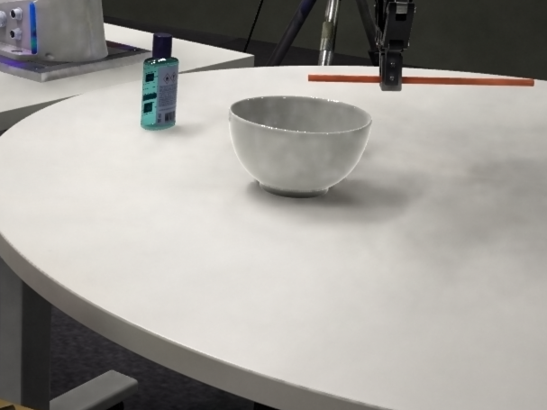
Please tell me the depth of the white bowl located at 277,141 as seen from the camera. Tell me briefly.
Answer: That's 1.18 meters.
Who is nearer to the camera, the orange straw located at 405,79 or pixel 428,270? Tell me briefly.
Answer: It's pixel 428,270.
Next: pixel 323,156 or the blue-green bottle located at 163,96, which is closer to the camera? Tell me briefly.
Answer: Pixel 323,156 is in front.
Which is at a greater distance from the camera, pixel 155,395 or pixel 384,202? Tell me briefly.
Answer: Pixel 155,395 lies farther out.
